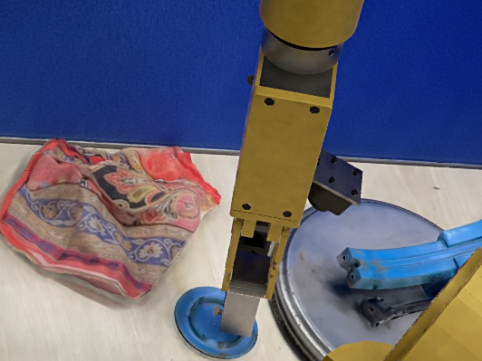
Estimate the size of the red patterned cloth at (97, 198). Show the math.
Actual size ≈ 12.1 cm
Edge pixels: (34, 153), (178, 255)
Size in pixels = √((178 - 34)² + (255 - 153)²) = 176 px
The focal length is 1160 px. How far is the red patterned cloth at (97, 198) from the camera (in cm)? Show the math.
Depth = focal length · actual size / size in pixels = 1160 · 12.1 / 176 = 79.8 cm
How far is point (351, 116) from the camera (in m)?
0.914
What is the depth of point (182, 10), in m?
0.782
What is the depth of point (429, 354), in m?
0.276
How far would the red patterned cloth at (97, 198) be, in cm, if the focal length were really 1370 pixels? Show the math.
Depth = focal length · actual size / size in pixels = 1370 · 12.1 / 176 = 94.2 cm
